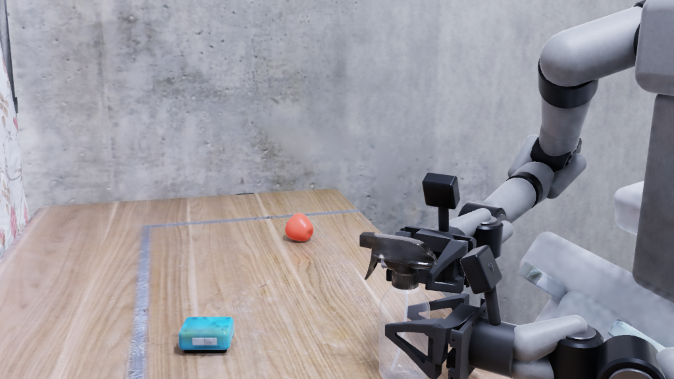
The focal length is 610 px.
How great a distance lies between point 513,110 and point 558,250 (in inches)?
25.78

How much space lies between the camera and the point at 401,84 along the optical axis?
5.401 ft

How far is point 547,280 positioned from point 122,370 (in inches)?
29.24

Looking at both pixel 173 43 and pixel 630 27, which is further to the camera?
pixel 173 43

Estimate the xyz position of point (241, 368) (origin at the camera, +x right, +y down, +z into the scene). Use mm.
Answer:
(-121, 228, 775)

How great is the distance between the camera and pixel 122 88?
1.48 m

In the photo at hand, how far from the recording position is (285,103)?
158.3 centimetres

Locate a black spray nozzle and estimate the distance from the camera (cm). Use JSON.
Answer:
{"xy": [405, 254], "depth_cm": 70.5}

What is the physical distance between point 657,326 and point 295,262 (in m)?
0.60

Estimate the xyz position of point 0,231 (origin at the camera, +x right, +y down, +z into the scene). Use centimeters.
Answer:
(-65.2, 8.1, 118.3)

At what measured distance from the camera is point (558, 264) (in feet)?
3.85

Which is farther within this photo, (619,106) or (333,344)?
(619,106)

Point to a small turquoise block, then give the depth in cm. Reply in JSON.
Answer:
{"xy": [191, 335], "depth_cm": 79.8}

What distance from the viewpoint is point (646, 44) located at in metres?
0.79

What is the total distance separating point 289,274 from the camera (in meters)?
1.07

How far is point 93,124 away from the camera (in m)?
1.48

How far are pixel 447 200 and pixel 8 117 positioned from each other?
0.99 metres

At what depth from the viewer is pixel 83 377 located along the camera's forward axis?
2.476 ft

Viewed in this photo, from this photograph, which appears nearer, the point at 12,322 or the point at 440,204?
the point at 440,204
